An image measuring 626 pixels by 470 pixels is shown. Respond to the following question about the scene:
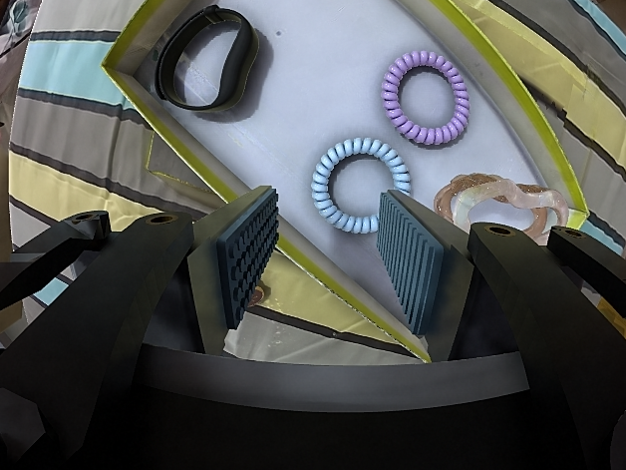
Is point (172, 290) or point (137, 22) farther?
point (137, 22)

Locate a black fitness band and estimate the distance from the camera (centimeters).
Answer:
(237, 56), 13.0 centimeters

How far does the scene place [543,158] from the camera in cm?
14.4

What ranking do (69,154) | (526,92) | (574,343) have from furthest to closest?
(69,154) > (526,92) > (574,343)

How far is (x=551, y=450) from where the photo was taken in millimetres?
10

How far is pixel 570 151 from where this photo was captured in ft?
0.501

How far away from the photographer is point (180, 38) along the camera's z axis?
132 mm

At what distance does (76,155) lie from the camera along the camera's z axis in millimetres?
170

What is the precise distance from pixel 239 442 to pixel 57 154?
0.267 meters

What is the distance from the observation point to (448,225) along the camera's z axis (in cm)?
6.6

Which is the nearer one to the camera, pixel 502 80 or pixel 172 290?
pixel 172 290

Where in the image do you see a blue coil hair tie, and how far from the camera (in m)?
[331,157], 0.154 m

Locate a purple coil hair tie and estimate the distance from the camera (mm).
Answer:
[397, 118], 146 mm

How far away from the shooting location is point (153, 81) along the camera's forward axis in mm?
152

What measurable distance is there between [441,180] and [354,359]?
14.6 centimetres

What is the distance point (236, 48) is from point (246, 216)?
110 millimetres

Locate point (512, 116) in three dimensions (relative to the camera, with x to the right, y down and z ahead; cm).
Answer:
(12.3, -7.3, 14.2)

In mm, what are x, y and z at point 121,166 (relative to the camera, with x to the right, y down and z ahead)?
(-135, -47, 173)

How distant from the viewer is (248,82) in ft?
0.498

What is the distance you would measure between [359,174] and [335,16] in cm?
9.6
